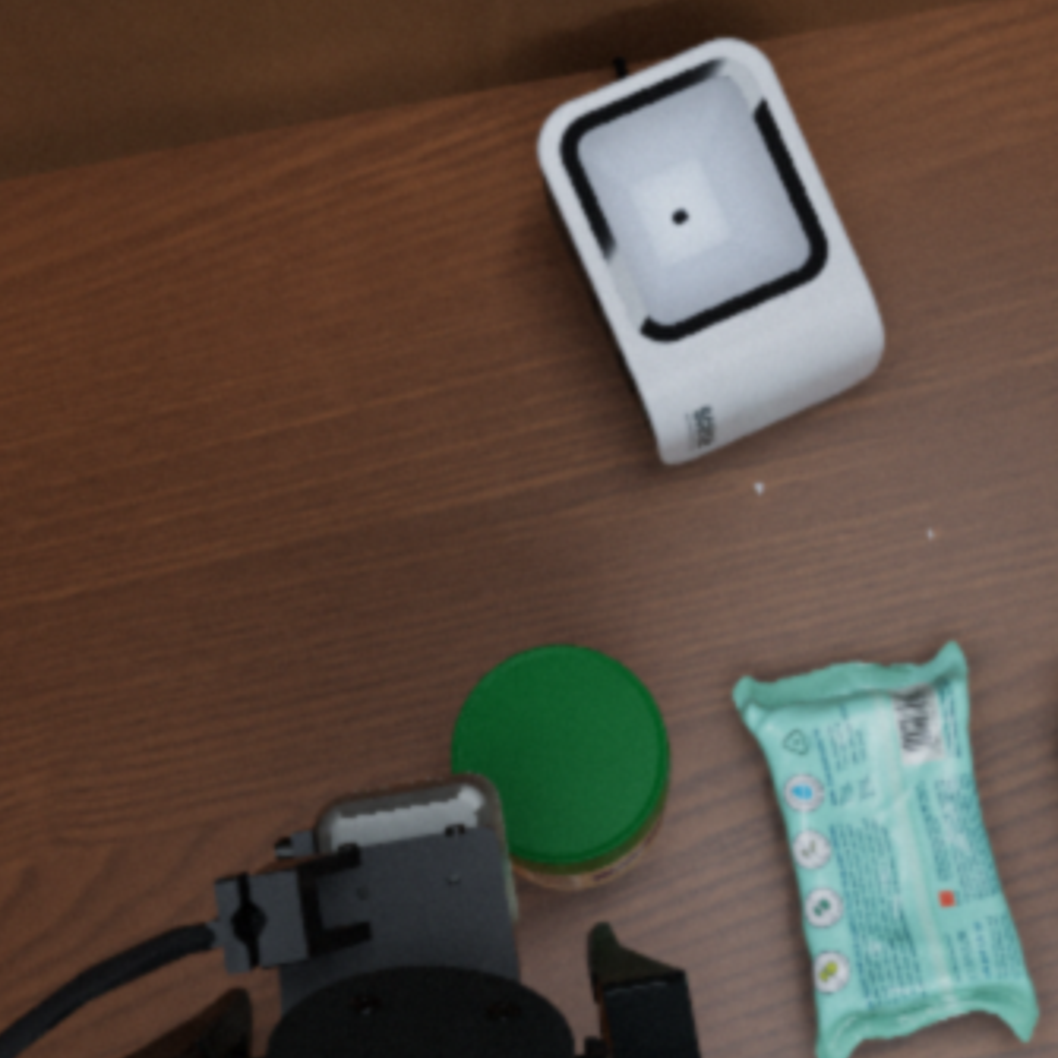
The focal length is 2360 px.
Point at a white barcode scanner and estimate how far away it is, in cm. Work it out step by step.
Location: (667, 263)
Opposite edges: (631, 76), (783, 416)
Apparent size = sqrt((783 - 631)^2 + (416 - 76)^2) = 372 px
True size: about 13.0 cm
Depth = focal length * true size / apparent size = 2360 * 13.0 / 372 = 82.5 cm
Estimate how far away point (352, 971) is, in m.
0.515
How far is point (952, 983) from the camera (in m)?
0.736
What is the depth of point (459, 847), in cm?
51.9
